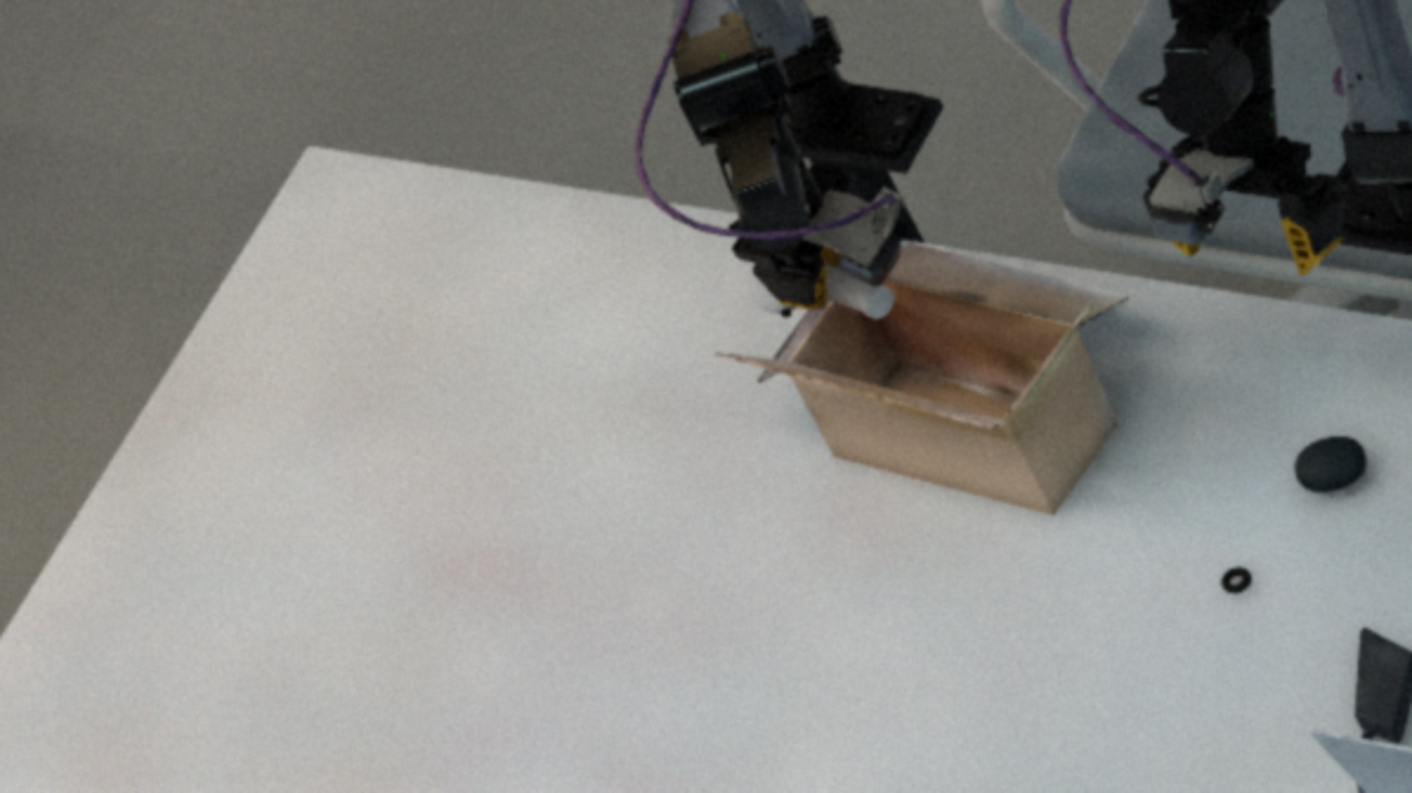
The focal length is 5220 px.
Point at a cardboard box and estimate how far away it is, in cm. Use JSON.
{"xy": [1002, 371], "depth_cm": 444.6}
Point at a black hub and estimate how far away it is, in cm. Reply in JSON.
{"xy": [1389, 699], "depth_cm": 408.1}
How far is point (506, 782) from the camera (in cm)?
439.4
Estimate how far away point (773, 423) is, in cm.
455.2
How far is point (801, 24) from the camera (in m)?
4.62
